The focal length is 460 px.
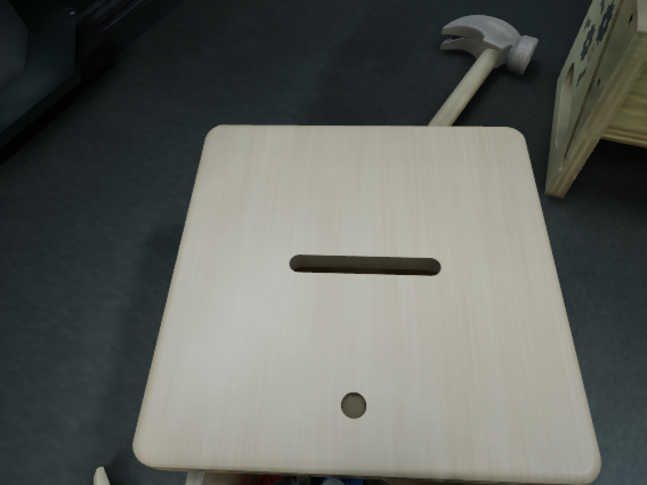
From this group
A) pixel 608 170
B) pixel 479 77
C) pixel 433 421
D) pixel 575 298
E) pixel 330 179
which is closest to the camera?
pixel 433 421

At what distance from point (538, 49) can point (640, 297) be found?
23.9 centimetres

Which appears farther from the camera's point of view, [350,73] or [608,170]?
[350,73]

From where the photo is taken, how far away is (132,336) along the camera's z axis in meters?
0.280

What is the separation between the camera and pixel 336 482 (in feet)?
0.559

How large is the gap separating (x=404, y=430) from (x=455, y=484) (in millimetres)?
101

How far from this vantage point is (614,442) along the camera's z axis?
0.238m

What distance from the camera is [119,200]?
0.335 m

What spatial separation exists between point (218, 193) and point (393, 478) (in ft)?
0.420

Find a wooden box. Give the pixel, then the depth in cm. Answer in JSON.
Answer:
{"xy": [423, 313], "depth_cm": 16.5}

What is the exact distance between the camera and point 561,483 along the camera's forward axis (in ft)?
0.446

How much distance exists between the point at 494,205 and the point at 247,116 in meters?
0.245

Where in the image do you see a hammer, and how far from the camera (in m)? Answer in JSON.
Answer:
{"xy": [490, 53], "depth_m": 0.372}

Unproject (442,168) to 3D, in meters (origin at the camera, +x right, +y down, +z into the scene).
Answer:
(0.052, -0.032, 0.199)

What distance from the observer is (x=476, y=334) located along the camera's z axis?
160 mm

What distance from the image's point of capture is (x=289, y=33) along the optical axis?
427 mm

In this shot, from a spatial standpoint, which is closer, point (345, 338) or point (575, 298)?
point (345, 338)

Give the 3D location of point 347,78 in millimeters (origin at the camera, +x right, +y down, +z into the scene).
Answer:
(21, -141, 392)

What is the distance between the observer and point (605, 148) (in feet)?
1.117
